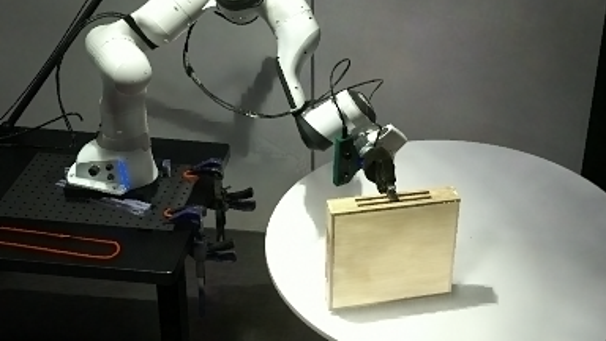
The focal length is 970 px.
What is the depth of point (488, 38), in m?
3.320
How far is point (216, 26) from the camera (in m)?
3.357
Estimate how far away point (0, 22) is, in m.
3.400
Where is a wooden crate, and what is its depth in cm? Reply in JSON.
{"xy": [371, 231], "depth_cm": 219.6}
